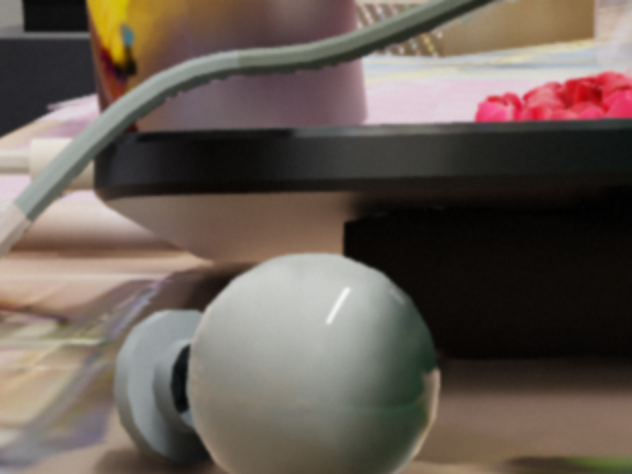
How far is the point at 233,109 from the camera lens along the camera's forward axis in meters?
0.474

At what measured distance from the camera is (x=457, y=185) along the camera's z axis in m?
0.230

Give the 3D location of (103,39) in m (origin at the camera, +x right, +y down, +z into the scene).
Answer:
(-0.058, -0.054, 0.487)

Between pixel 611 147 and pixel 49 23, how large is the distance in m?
0.773

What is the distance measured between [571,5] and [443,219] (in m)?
0.542

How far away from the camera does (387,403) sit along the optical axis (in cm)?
17.9

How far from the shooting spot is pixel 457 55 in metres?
0.720

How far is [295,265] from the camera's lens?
18.4cm

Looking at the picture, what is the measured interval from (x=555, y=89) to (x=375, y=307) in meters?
0.341

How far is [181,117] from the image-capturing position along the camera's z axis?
475mm

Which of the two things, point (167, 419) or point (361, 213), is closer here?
point (167, 419)

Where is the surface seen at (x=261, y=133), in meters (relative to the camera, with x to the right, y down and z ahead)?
(-0.007, -0.014, 0.232)

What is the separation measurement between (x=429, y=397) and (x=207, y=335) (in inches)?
0.93

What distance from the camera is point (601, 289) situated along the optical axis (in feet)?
0.798

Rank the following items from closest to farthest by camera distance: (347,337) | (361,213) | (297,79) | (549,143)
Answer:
1. (347,337)
2. (549,143)
3. (361,213)
4. (297,79)

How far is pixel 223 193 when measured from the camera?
23.2cm

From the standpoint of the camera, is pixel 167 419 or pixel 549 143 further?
pixel 549 143
